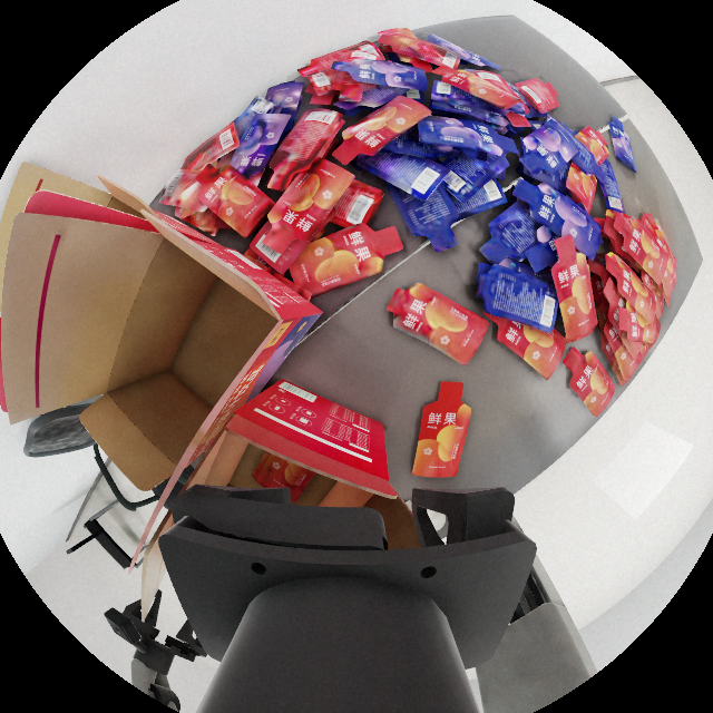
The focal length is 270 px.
What's the depth to the blue sachet near [436, 207]?
Answer: 296 millimetres
How long would a straight line from the spot at pixel [181, 364] to the blue sachet near [436, 207] be?
Answer: 425 millimetres
Does the spot at pixel [98, 341] sit beyond the 83 millimetres mark from the camera? Write 1 for yes and 0 for no.
Answer: 1
Measure the spot at pixel [323, 449] to the spot at pixel [98, 341], straight line.
Answer: 260 millimetres
